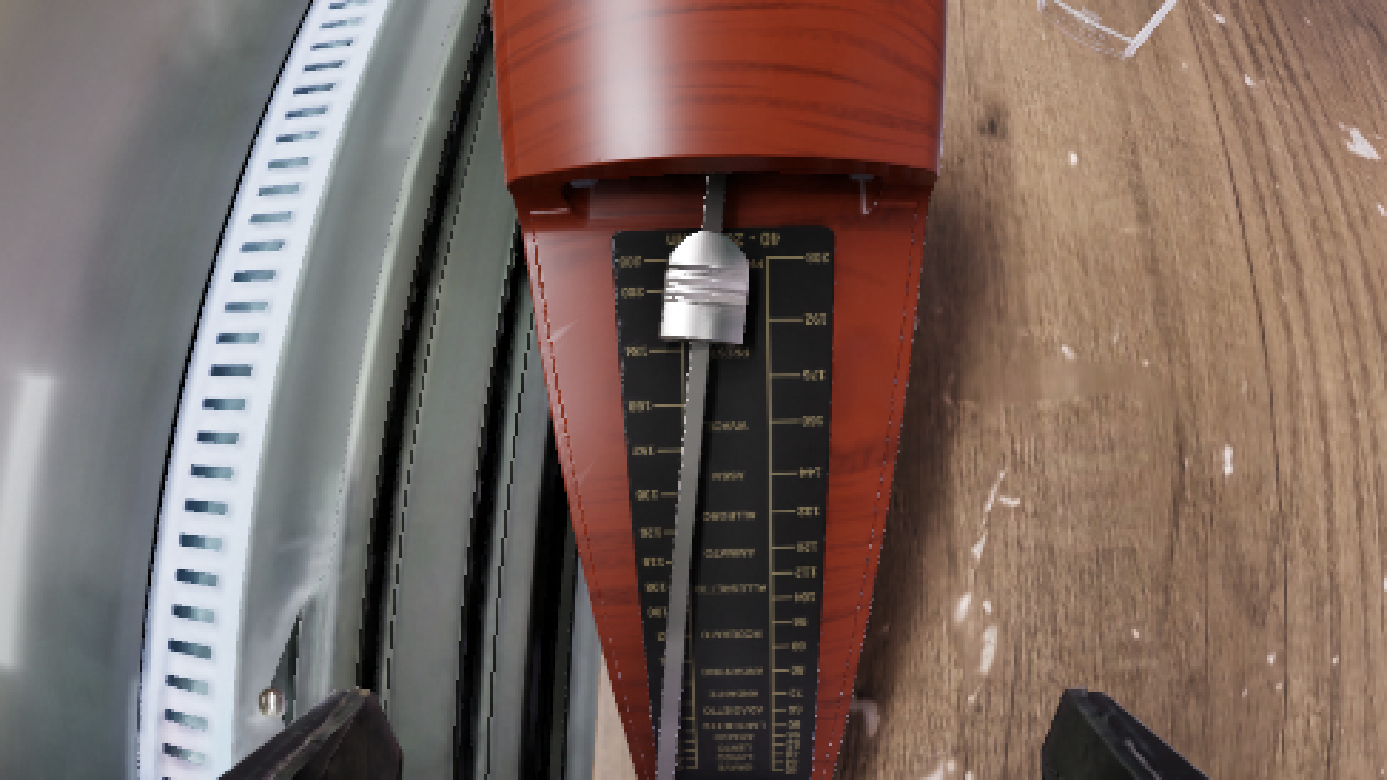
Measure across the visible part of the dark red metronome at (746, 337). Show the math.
Actual size ~ 7.2 cm
Edge pixels: (538, 337), (914, 337)
Size in the image = 914 - 538 = 376 px
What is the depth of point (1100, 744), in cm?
8.0
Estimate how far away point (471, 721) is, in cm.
20.3
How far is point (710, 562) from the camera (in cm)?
15.4
